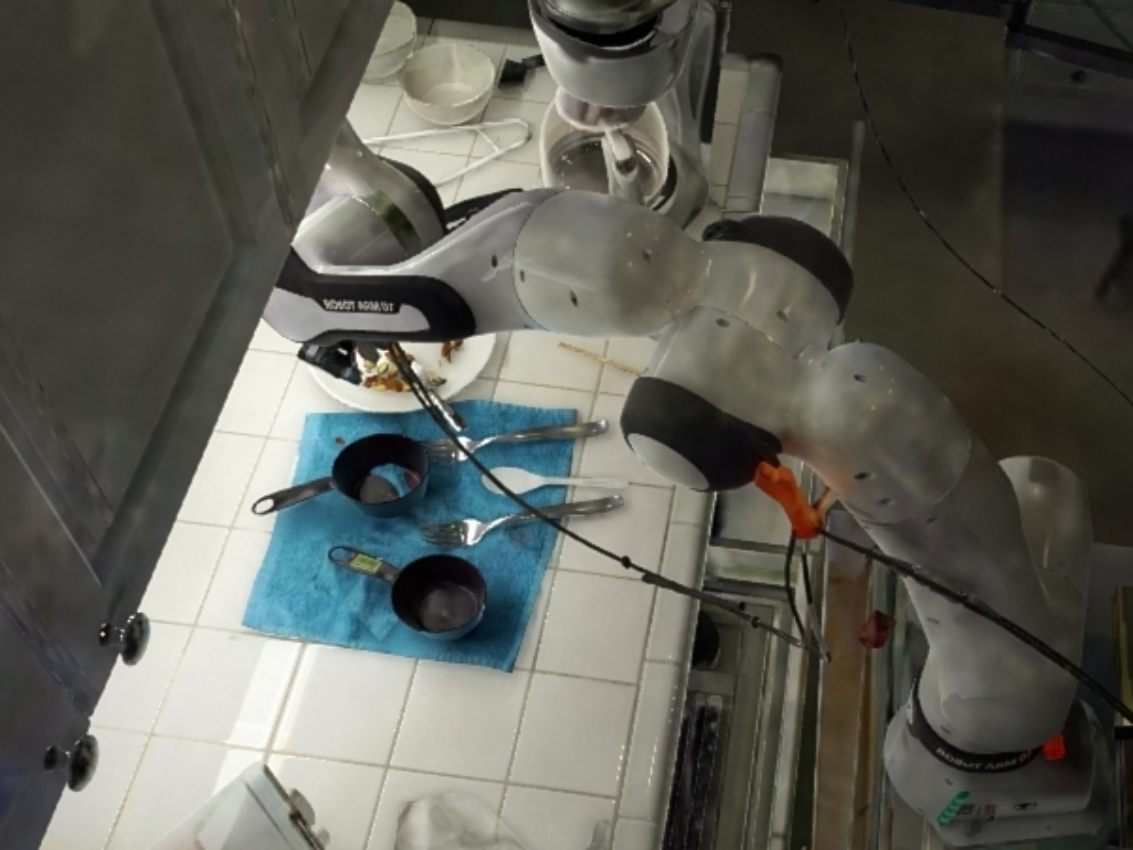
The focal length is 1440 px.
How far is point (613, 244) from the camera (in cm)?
101.2
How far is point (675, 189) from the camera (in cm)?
171.0
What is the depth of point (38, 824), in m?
0.788
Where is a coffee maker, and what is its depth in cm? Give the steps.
Pixel: (662, 36)
Opposite edges: (546, 63), (720, 83)
Apparent size = sqrt((720 - 546)^2 + (83 - 63)^2) = 175 px
Real size ≈ 20.2 cm
Distance from the camera = focal length * real size / apparent size = 1440 * 20.2 / 175 = 166.2 cm
